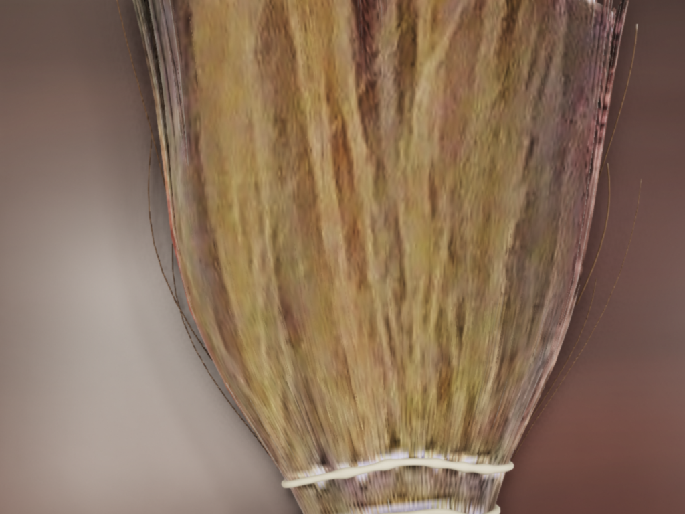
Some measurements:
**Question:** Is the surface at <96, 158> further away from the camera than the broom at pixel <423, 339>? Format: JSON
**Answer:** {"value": true}

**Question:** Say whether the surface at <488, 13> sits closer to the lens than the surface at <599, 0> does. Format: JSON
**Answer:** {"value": true}

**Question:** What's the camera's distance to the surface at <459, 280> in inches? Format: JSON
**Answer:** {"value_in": 7.2}

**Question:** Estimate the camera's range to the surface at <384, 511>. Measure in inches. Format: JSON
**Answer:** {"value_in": 6.5}

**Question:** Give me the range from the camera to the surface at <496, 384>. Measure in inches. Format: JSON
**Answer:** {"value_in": 7.1}

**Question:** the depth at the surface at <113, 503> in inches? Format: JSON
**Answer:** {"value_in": 7.2}

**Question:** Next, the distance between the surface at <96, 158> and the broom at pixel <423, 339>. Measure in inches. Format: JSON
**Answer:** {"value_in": 4.5}

